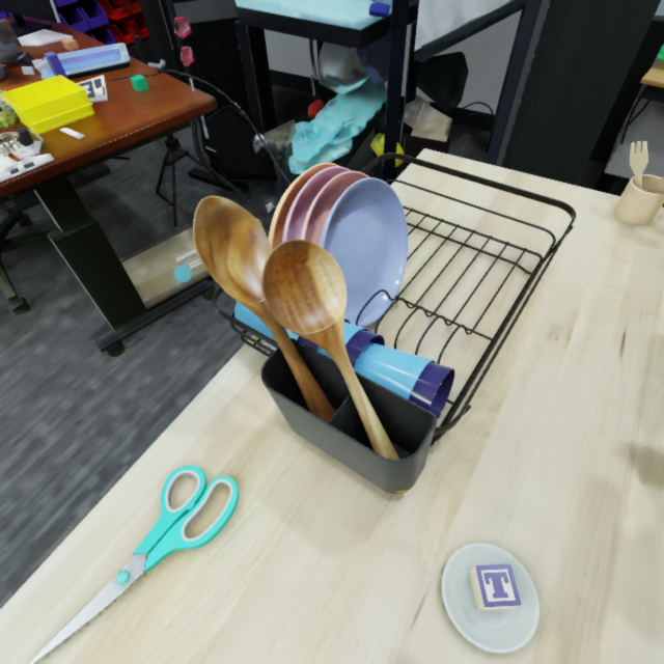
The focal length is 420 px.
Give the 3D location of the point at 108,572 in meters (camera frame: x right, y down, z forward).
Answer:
(-0.206, 0.221, 0.386)

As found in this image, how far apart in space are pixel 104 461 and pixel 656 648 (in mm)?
1429

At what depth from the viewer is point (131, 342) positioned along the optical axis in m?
1.658

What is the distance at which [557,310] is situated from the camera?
0.566 m

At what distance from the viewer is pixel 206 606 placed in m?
0.366

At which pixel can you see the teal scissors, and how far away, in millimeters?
(162,544), 390 millimeters

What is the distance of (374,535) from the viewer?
39.7cm

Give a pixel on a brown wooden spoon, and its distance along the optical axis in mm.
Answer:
(221, 220), 364 mm

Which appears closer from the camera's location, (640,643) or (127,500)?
(640,643)

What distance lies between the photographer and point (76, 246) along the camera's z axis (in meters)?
1.320

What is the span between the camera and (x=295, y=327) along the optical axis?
332 mm

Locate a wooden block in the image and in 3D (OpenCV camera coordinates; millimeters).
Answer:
(499, 588), at (135, 206, 337)

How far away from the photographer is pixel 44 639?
355mm

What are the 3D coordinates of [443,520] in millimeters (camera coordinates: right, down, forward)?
(107, 181, 403)

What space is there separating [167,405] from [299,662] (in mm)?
1260

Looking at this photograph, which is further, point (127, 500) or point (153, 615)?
point (127, 500)

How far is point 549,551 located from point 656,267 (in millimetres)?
463

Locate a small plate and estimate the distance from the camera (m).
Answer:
[512, 631], 0.342 m

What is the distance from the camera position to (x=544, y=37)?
128.4 centimetres

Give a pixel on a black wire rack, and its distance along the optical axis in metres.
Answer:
(518, 191), 0.583 metres

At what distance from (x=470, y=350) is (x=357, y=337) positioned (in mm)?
181

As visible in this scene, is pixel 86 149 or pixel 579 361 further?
pixel 86 149
